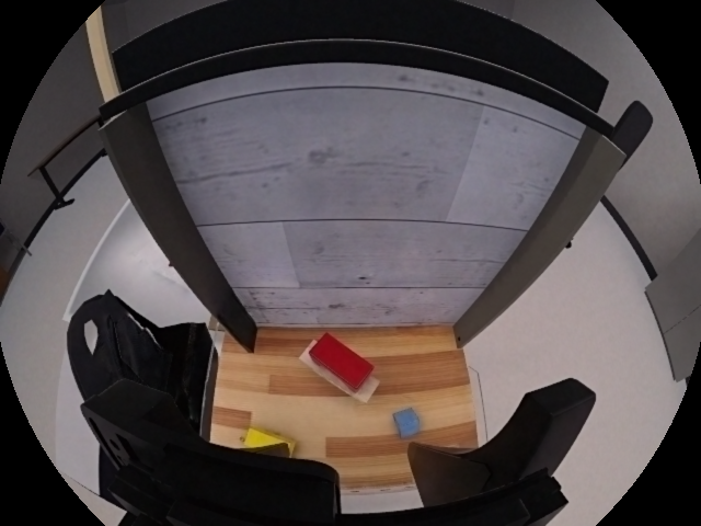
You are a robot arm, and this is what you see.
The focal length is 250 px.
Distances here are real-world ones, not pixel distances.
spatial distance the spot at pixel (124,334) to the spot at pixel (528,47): 65.8 cm
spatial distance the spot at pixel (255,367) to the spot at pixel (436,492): 32.7 cm
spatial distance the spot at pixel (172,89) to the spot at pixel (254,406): 37.2 cm
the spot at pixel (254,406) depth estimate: 30.0 cm
